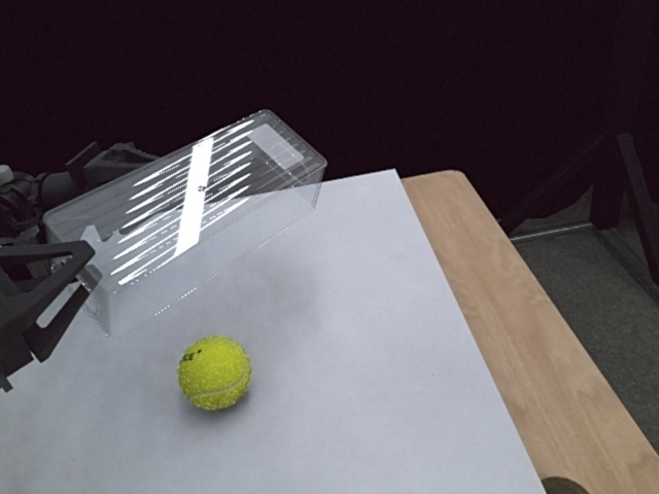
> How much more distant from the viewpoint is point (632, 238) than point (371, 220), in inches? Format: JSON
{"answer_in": 37.3}
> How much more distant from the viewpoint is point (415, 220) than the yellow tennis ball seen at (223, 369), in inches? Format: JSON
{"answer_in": 9.6}
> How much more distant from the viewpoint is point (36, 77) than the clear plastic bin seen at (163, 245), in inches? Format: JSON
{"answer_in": 46.2}
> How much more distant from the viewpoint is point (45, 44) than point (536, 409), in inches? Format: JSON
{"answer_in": 43.4}
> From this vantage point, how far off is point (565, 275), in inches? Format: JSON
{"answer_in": 62.5}
